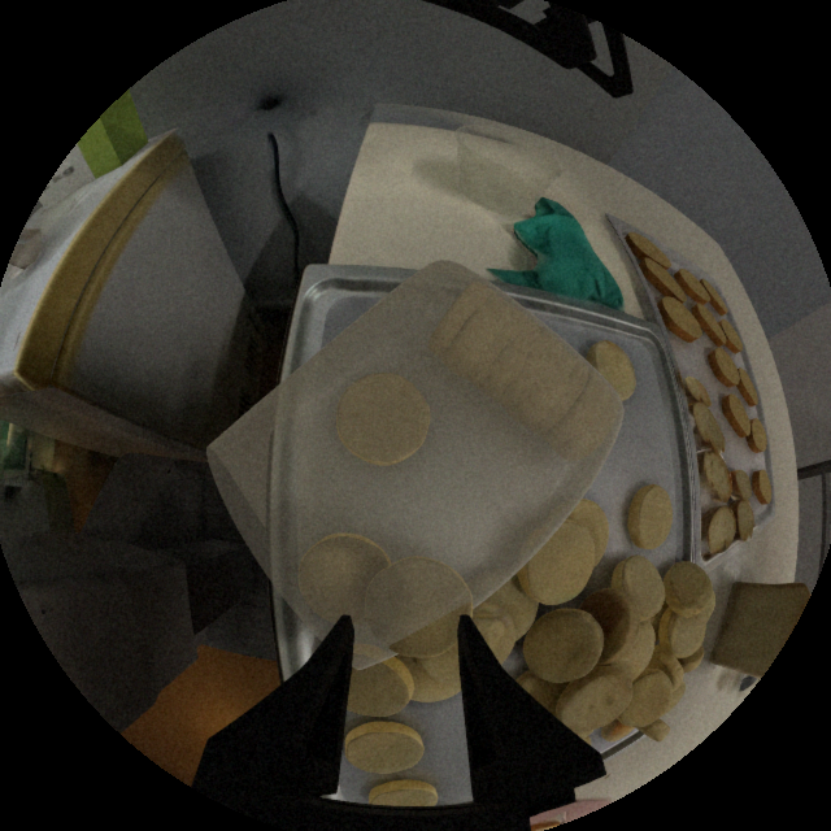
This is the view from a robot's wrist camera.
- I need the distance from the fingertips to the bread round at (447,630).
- ~30 mm
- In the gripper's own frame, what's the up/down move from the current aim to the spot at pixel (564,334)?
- 103 mm up
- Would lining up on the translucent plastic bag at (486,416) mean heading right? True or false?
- true
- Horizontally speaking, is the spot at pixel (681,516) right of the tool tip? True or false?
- true
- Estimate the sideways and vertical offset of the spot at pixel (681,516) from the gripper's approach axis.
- 250 mm right, 39 mm down
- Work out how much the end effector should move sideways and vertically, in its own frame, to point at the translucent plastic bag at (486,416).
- 35 mm right, 68 mm up
